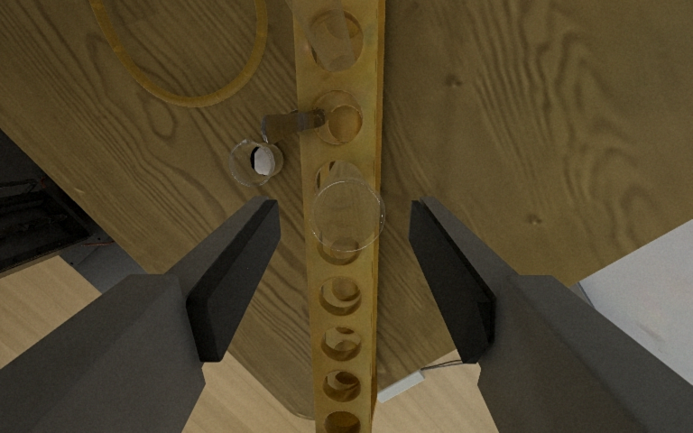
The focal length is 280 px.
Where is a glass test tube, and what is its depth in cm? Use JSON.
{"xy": [351, 198], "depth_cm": 15.0}
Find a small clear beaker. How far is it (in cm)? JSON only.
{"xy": [251, 177], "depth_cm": 26.4}
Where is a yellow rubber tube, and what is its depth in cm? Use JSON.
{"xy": [186, 102], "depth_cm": 26.8}
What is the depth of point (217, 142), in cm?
28.7
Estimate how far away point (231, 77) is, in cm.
26.9
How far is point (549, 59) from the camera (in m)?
0.26
